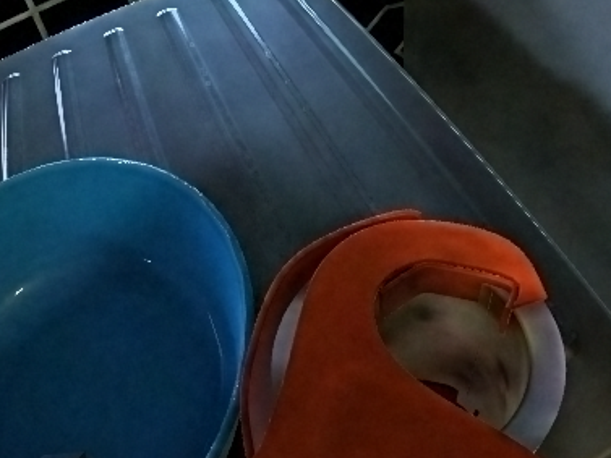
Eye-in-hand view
Depth estimate for point [503, 209], please. Give it in cm. Format: JSON

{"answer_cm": 18.4}

Depth estimate for point [446, 251], please. Give it in cm. Format: JSON

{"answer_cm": 10.3}

Depth estimate for point [36, 266], please. Give it in cm. Format: JSON

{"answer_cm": 17.8}

Depth estimate for point [136, 347], please. Give it in cm. Format: JSON

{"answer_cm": 16.5}

